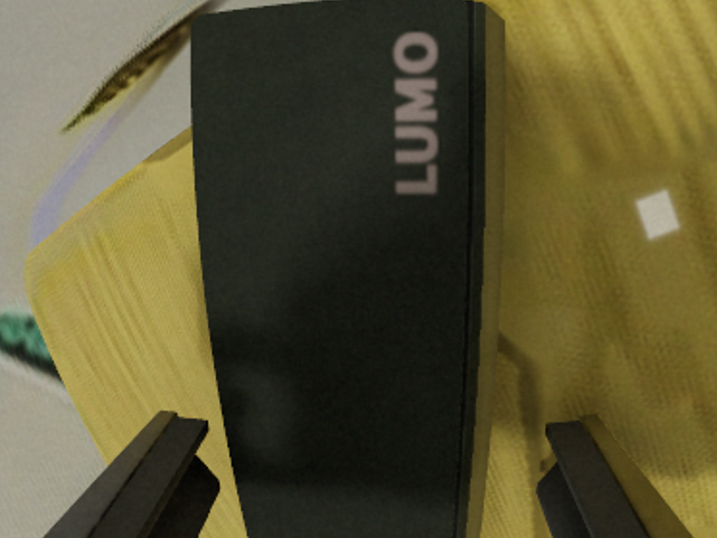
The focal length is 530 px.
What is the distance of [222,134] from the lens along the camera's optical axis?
0.283ft

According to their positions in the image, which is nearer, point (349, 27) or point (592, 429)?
point (349, 27)

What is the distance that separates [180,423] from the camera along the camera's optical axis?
0.11m

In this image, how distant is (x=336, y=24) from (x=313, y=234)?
35mm

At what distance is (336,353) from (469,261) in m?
0.03

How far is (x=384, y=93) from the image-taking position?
0.08 meters

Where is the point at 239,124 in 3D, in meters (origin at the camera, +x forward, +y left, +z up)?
(0.085, 0.020, 0.024)

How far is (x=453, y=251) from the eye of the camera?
8.3cm

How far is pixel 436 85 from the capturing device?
0.08 m

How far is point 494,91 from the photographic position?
83 mm

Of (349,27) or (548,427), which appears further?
(548,427)

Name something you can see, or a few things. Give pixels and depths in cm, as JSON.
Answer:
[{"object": "black rectangular box", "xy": [313, 288], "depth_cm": 9.1}]

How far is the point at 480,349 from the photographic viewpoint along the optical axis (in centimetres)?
9.2

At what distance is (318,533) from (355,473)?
22 mm

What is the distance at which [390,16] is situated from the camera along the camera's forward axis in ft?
0.24

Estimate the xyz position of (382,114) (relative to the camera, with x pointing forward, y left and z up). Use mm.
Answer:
(79, -4, 24)

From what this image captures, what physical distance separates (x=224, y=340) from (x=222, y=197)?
0.03 m
